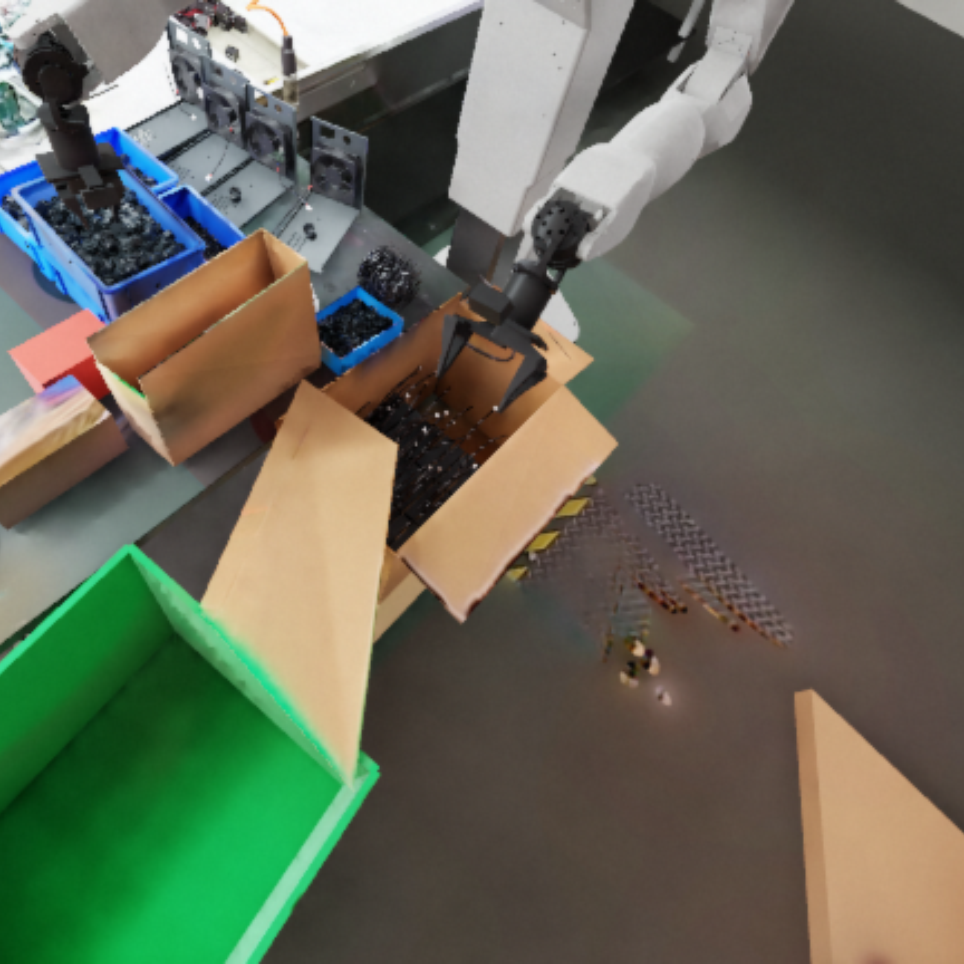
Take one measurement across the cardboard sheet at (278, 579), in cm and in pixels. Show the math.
True size: about 23.1 cm
Opposite edges: (215, 571), (379, 592)
Size in the image = sqrt((379 - 215)^2 + (592 - 571)^2) = 165 px
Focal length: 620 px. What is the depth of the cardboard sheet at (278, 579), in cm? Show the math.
Depth = focal length * true size / size in the image = 620 * 23.1 / 165 = 86.8 cm
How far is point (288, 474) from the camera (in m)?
0.950
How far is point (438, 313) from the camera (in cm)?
117.7
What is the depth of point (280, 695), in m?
0.817
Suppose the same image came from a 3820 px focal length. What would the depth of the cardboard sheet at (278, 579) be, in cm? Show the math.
Depth = focal length * true size / size in the image = 3820 * 23.1 / 165 = 534.8 cm
